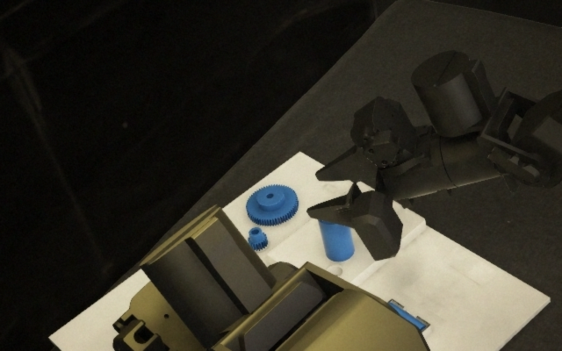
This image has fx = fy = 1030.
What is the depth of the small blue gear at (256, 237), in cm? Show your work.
True size: about 2.5 cm
Opposite edges: (253, 228), (260, 249)
Size in the image = sqrt((260 - 253)^2 + (249 - 228)^2) = 22 px
Distance from the camera = focal length * true size / size in the image = 1030 * 2.5 / 22 = 117.0 cm
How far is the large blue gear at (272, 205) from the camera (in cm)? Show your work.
True size: about 6.3 cm
Opposite edges: (245, 205), (298, 205)
Size in the image = 298 - 245 = 53 px
Distance from the camera = focal length * true size / size in the image = 1030 * 6.3 / 53 = 122.4 cm
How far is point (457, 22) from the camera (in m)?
1.446
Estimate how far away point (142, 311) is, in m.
0.637
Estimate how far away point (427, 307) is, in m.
1.067
